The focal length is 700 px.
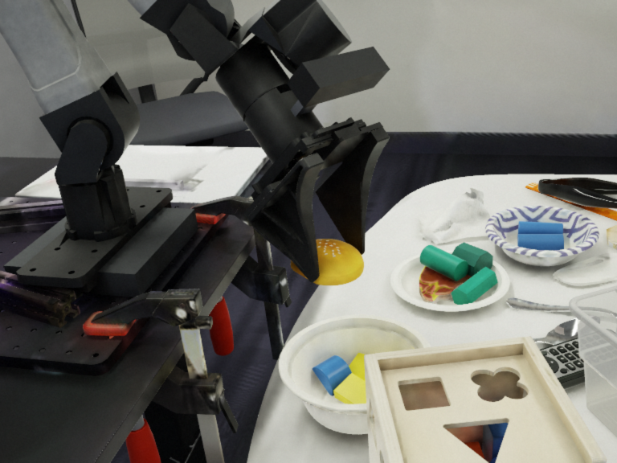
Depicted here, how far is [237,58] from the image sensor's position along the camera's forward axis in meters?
0.62

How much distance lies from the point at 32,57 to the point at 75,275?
19.4 centimetres

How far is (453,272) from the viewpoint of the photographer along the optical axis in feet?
2.93

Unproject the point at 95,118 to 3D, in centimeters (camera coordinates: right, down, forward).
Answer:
(-19.2, -10.1, 63.2)

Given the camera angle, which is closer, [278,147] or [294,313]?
[278,147]

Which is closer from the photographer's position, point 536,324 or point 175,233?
point 175,233

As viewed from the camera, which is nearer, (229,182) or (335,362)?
(335,362)

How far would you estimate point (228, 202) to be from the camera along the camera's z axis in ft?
2.50

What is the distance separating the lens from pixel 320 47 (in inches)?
23.88

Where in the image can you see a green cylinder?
(436, 256)

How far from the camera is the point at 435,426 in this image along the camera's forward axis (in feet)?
1.67

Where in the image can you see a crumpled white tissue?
[475,216]

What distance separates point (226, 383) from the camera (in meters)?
1.96

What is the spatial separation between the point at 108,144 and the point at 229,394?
1384 millimetres

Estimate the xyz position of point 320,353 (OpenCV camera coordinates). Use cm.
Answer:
(1.4, 13.2, 75.9)

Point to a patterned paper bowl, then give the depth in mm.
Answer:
[581, 235], 972 mm

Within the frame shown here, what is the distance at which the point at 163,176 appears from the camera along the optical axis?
0.93 m

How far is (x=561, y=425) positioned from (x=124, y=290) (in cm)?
39.4

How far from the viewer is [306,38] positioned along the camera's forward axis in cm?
60.2

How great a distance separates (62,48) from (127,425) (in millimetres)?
324

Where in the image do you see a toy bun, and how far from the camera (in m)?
[348, 269], 0.628 m

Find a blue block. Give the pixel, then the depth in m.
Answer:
(339, 373), 0.739 m
